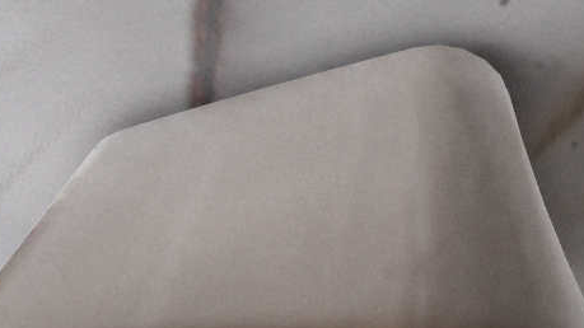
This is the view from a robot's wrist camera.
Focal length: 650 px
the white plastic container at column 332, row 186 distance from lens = 107 mm
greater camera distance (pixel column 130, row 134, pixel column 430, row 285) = pixel column 130, row 134
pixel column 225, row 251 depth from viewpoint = 102 mm
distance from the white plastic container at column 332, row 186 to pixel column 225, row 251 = 21 mm
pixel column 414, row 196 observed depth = 99 mm
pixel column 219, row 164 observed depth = 126 mm
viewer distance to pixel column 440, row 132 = 113 mm
